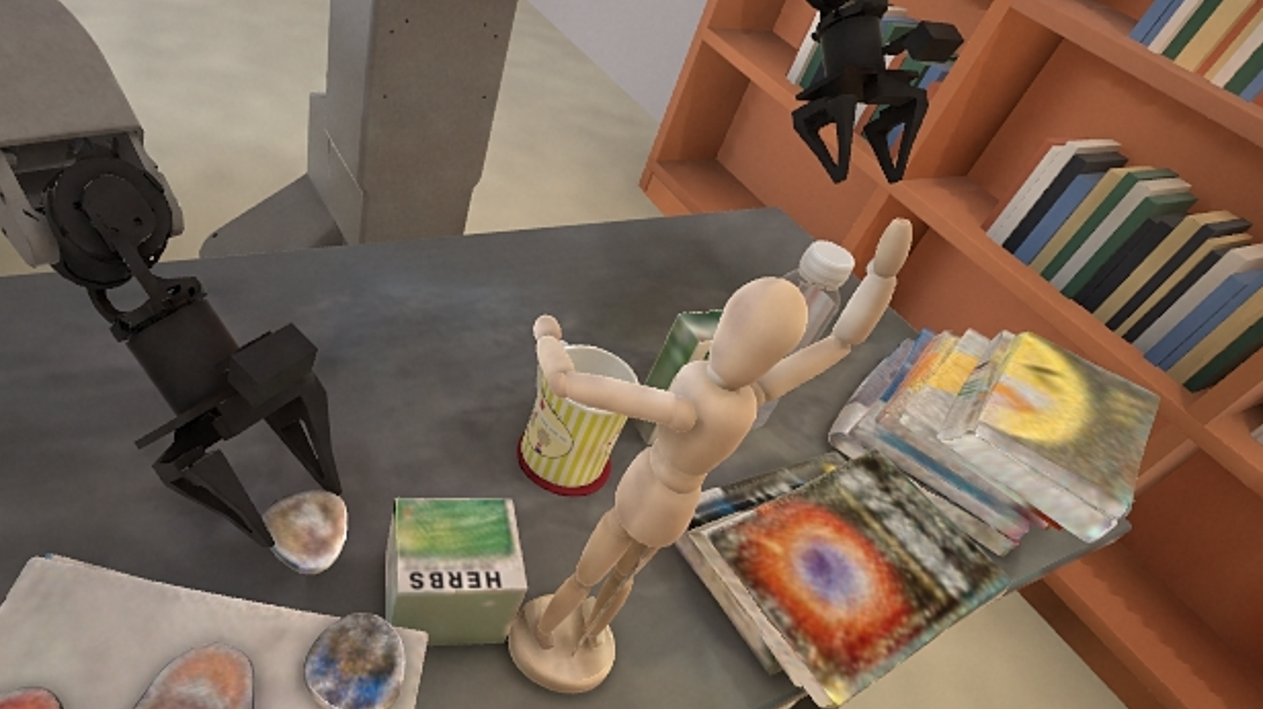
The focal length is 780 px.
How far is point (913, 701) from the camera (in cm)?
151.3
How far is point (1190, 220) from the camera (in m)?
1.43
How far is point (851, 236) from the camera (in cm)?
196.4
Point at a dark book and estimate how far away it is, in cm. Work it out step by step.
Location: (880, 589)
Endpoints: (797, 487), (918, 649)
Size in pixels = √((918 - 797)² + (649 - 487)²) = 202 px
True size ≈ 15.5 cm
Depth = focal length · true size / size in pixels = 780 · 15.5 / 202 = 59.9 cm
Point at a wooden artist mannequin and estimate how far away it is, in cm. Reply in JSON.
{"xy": [665, 492], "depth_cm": 39.8}
